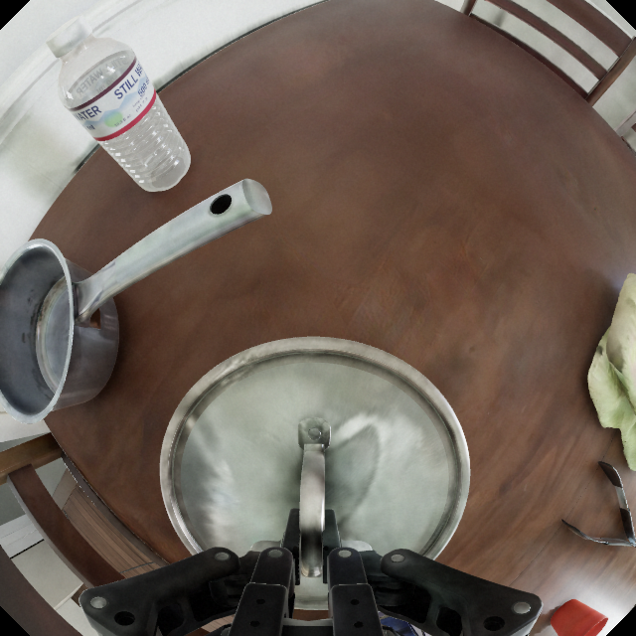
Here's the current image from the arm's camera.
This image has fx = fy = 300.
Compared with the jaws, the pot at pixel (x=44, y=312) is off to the left.
